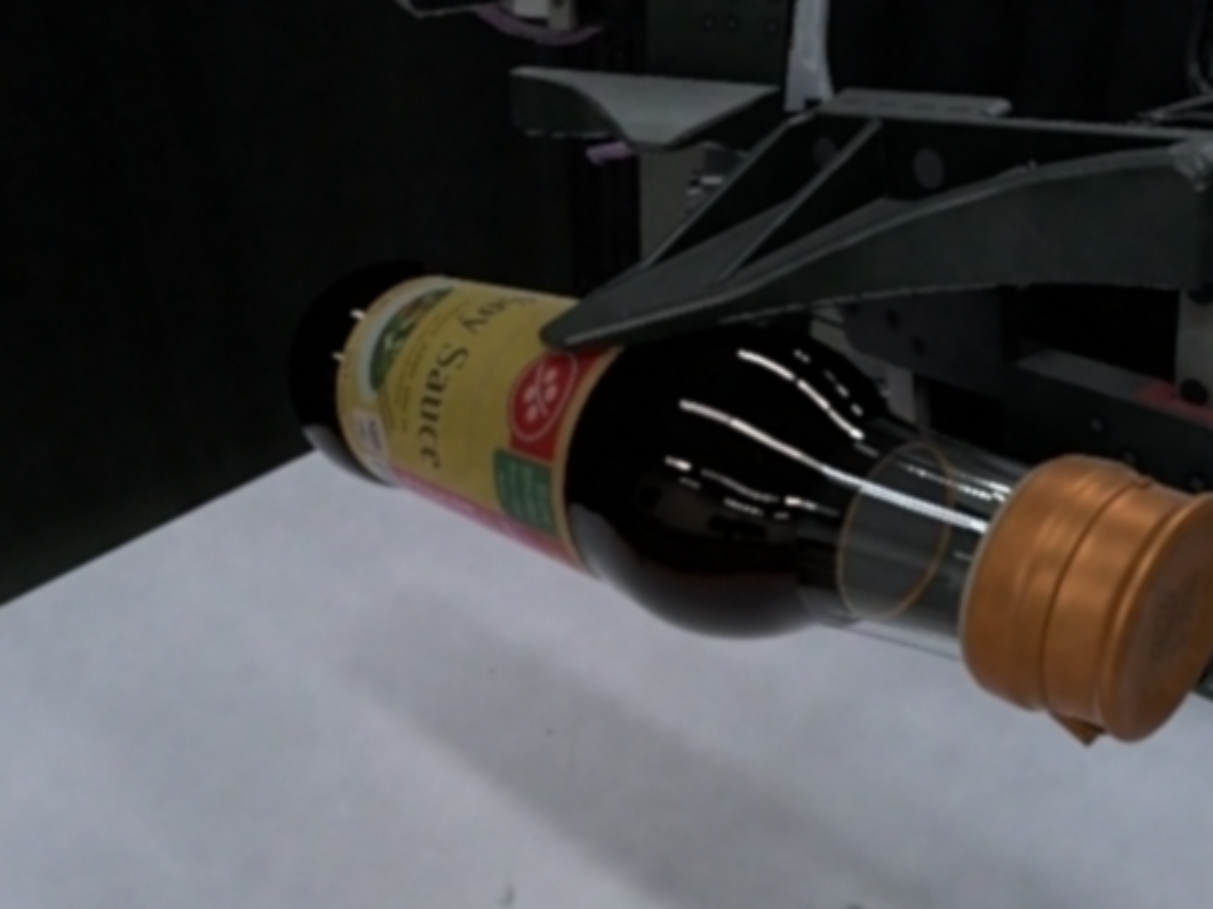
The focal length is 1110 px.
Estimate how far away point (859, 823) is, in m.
0.424
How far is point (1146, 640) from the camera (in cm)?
16.3
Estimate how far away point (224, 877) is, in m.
0.429
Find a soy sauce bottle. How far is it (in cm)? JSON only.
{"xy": [410, 381], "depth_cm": 27.3}
